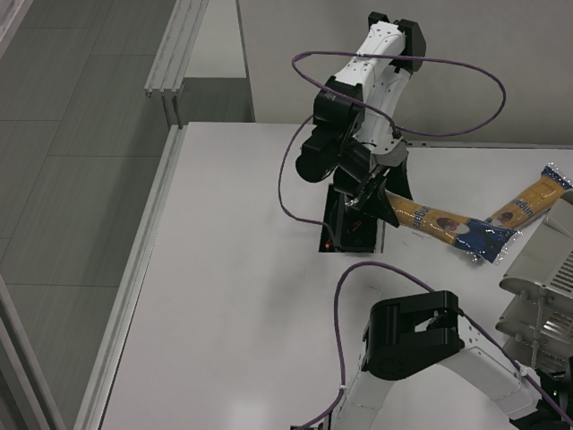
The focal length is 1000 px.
3D distance between the pasta bag at (493,250) and the spot at (112,232): 174 cm
the spot at (444,184) vs the pasta bag at (493,250) nearer: The pasta bag at (493,250)
estimated depth of the spot at (2,35): 87 cm
